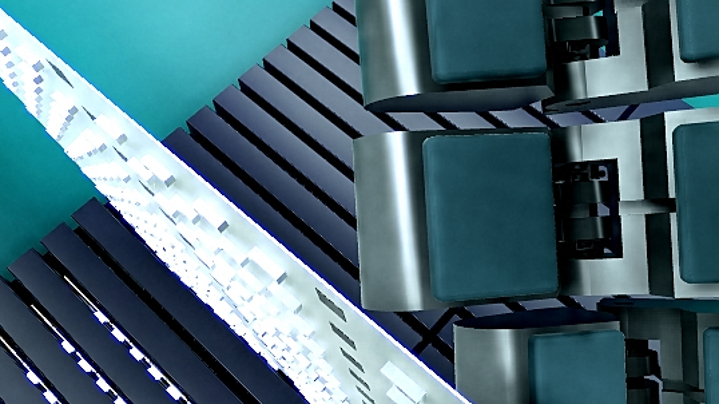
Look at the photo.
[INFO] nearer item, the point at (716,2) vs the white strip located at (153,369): point at (716,2)
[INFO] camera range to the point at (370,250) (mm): 88
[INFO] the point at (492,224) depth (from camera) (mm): 85
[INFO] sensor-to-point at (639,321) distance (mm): 109
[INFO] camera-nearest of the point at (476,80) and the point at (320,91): point at (476,80)
